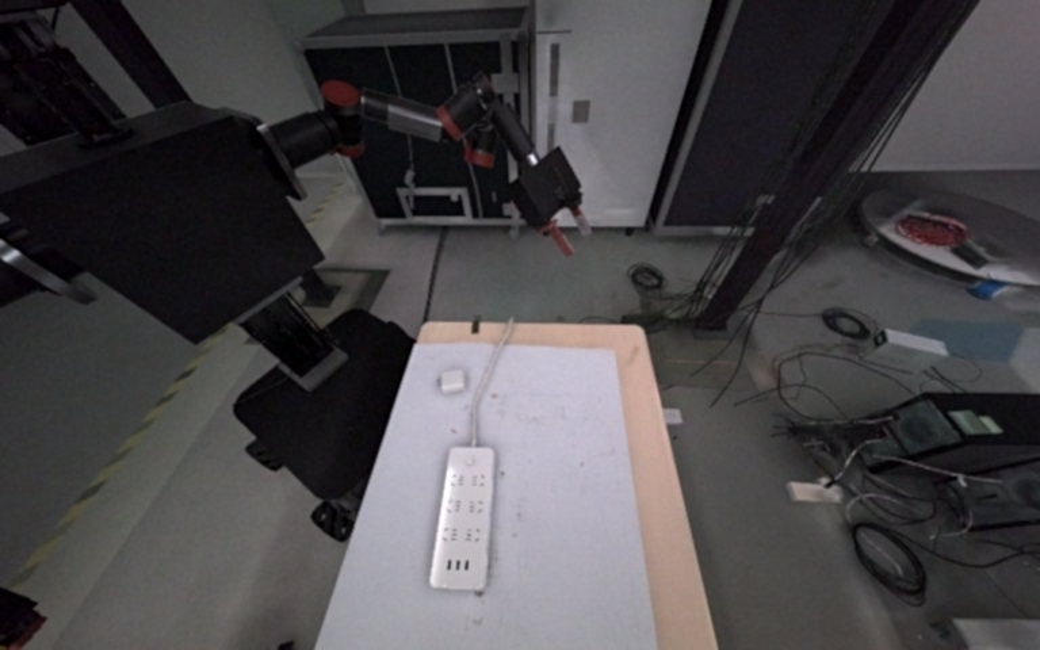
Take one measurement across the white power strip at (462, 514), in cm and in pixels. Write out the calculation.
Real size ~ 8.8 cm
Edge pixels: (440, 512), (489, 517)
Size in the image = sqrt((489 - 440)**2 + (517 - 512)**2) = 49 px
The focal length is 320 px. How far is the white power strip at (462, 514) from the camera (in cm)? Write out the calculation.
Depth = focal length * real size / size in the image = 320 * 8.8 / 49 = 57.5 cm
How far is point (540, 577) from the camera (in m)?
0.520
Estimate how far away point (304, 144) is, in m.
0.652
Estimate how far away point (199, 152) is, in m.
0.505
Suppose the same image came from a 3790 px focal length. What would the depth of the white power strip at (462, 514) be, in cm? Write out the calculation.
Depth = focal length * real size / size in the image = 3790 * 8.8 / 49 = 680.7 cm
